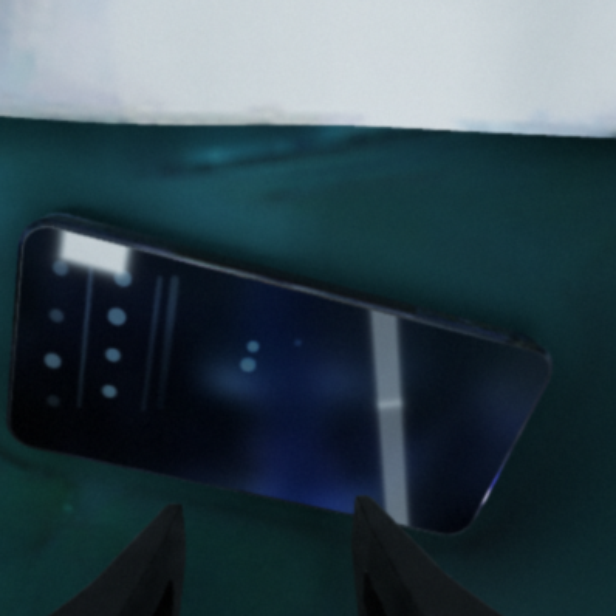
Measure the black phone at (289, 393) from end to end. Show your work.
Real size ≈ 16.2 cm
Edges: (12, 321), (512, 451)
Size in the image = √((512 − 12)² + (451 − 321)²) = 517 px
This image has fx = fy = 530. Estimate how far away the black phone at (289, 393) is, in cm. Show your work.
Depth = focal length × real size / size in the image = 530 × 16.2 / 517 = 16.6 cm
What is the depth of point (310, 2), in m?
0.12
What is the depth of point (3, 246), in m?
0.16
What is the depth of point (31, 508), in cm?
20.2
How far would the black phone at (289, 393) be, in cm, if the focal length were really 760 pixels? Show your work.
Depth = focal length × real size / size in the image = 760 × 16.2 / 517 = 23.8 cm
